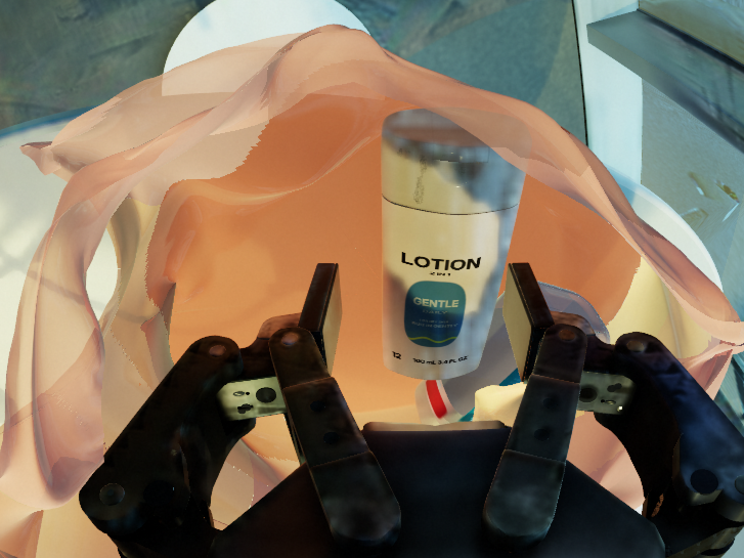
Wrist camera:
What lateral correction lines the TCP up with the point at (715,272)? Answer: right: 20.3 cm
The point at (715,272) relative to the end effector axis, up/down, as seen from the wrist camera? Answer: down: 6.2 cm
Please tell me the depth of the point at (715,272) as seen from the camera. Answer: 28.3 cm
